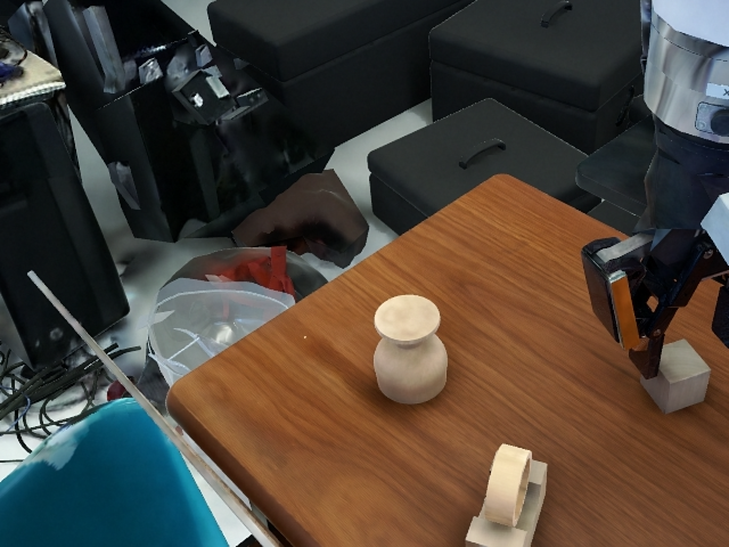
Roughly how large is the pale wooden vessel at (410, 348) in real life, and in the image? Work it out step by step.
True span ≈ 7.1 cm
Edges: (410, 295), (410, 404)
Apparent span = 404 - 295 = 109 px
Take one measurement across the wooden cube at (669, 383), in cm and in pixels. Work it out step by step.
True span ≈ 3.9 cm
Edges: (652, 398), (701, 358)
Apparent span = sqrt((701 - 652)^2 + (398 - 358)^2) = 63 px
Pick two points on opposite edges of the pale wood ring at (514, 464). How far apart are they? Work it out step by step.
True span ≈ 3.9 cm
Edges: (498, 522), (517, 447)
Apparent span = sqrt((517 - 498)^2 + (522 - 447)^2) = 77 px
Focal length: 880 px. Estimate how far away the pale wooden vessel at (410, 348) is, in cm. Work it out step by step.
Depth = focal length * true span / apparent span = 880 * 7.1 / 109 = 57.3 cm
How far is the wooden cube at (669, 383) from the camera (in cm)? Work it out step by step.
Depth = focal length * true span / apparent span = 880 * 3.9 / 63 = 54.5 cm
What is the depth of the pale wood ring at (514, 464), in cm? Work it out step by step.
Depth = focal length * true span / apparent span = 880 * 3.9 / 77 = 44.6 cm
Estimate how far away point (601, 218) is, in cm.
166.8
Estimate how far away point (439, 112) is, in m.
2.123
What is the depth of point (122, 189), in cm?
158.9
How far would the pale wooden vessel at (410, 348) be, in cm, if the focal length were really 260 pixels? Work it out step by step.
Depth = focal length * true span / apparent span = 260 * 7.1 / 109 = 16.9 cm
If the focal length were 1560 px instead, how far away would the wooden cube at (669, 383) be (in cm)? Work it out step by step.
Depth = focal length * true span / apparent span = 1560 * 3.9 / 63 = 96.6 cm
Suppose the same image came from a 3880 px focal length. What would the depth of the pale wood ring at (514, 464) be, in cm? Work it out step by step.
Depth = focal length * true span / apparent span = 3880 * 3.9 / 77 = 196.5 cm
